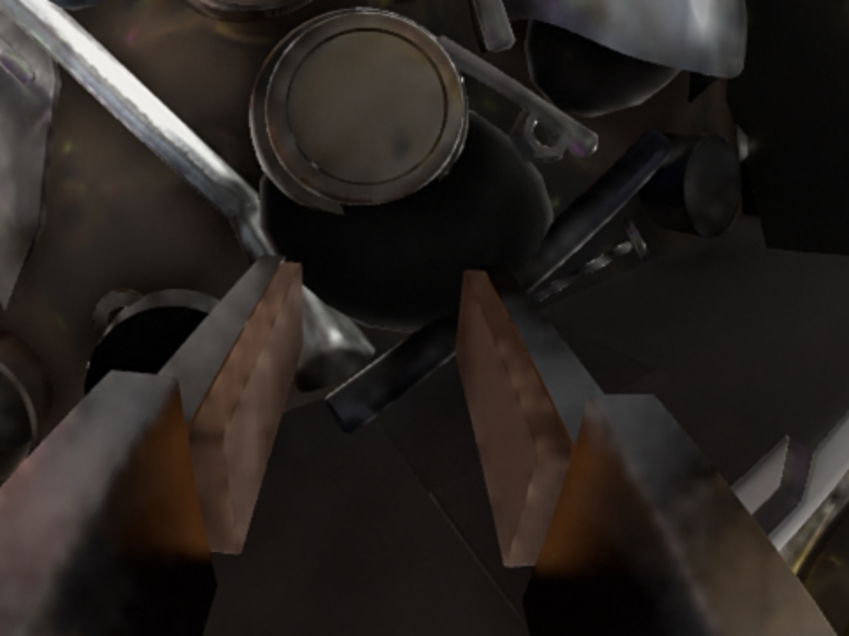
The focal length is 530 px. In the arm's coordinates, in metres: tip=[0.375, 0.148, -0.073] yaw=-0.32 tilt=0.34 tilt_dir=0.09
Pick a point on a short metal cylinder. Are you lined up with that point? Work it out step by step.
Short metal cylinder: pixel (362, 86)
Where the gripper would land: (348, 280)
Gap right in the image ≈ -0.001 m
Gap up in the image ≈ 0.038 m
Image right, in the arm's axes = (cos(yaw), sin(yaw)) = (cos(-0.32), sin(-0.32)) = (0.949, -0.315)
Image up, in the arm's axes = (-sin(yaw), cos(yaw)) = (0.315, 0.949)
Move = gap right · image right + gap up · image up = -0.001 · (0.949, -0.315) + 0.038 · (0.315, 0.949) = (0.011, 0.036) m
New position = tip + move = (0.375, 0.148) + (0.011, 0.036) = (0.386, 0.184) m
Length of the move = √(0.011² + 0.036²) = 0.038 m
Lined up (within 0.02 m)? 0.038 ≥ 0.02, so no
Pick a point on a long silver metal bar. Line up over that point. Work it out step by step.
Long silver metal bar: pixel (48, 27)
Where the gripper would land: (348, 280)
Gap right in the image ≈ -0.061 m
Gap up in the image ≈ 0.051 m
Image right, in the arm's axes = (cos(yaw), sin(yaw)) = (cos(-0.32), sin(-0.32)) = (0.949, -0.315)
Image up, in the arm's axes = (-sin(yaw), cos(yaw)) = (0.315, 0.949)
Move = gap right · image right + gap up · image up = -0.061 · (0.949, -0.315) + 0.051 · (0.315, 0.949) = (-0.042, 0.068) m
New position = tip + move = (0.375, 0.148) + (-0.042, 0.068) = (0.333, 0.216) m
Length of the move = √((-0.042)² + 0.068²) = 0.080 m
Lined up already (within 0.02 m)? 0.080 ≥ 0.02, so no
